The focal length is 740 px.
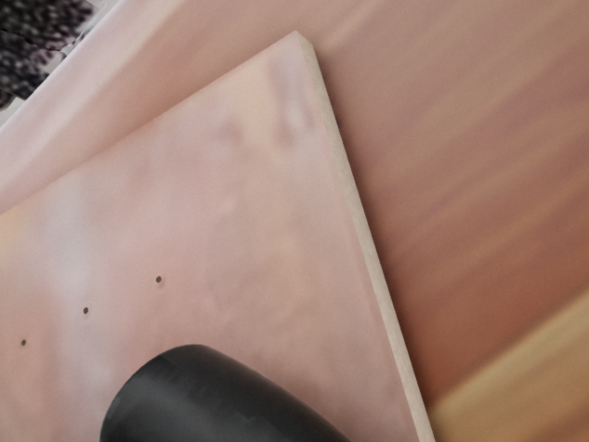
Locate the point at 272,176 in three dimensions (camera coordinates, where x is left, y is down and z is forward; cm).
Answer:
(0.8, -1.5, 25.9)

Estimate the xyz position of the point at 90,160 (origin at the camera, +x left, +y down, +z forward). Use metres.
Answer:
(0.086, -0.026, 0.313)

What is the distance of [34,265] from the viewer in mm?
315

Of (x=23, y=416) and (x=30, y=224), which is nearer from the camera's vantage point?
(x=23, y=416)

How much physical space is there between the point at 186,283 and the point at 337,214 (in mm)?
65

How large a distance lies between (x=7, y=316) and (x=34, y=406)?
0.044 m

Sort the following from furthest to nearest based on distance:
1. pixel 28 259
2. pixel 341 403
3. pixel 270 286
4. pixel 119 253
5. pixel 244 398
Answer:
pixel 28 259, pixel 119 253, pixel 270 286, pixel 341 403, pixel 244 398

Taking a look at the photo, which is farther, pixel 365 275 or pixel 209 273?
pixel 209 273

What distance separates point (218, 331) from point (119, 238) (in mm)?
65

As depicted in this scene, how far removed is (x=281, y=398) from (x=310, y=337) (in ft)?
0.132

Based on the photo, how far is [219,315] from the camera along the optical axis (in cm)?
25.6

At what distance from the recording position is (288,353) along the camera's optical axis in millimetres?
237

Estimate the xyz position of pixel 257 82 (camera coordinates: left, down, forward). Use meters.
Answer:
(0.014, -0.051, 0.274)

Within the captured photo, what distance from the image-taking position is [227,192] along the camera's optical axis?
26.8 centimetres

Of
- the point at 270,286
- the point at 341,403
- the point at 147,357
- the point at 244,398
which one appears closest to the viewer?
the point at 244,398

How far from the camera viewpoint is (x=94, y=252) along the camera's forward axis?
0.977ft

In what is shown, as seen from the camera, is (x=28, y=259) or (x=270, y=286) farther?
(x=28, y=259)

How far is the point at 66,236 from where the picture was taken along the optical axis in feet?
1.014

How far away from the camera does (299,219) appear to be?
24.8 cm

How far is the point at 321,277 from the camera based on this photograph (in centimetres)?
23.8

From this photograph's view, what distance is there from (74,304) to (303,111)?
12.1cm

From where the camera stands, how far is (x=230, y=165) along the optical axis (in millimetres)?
271

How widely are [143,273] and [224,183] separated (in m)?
0.047
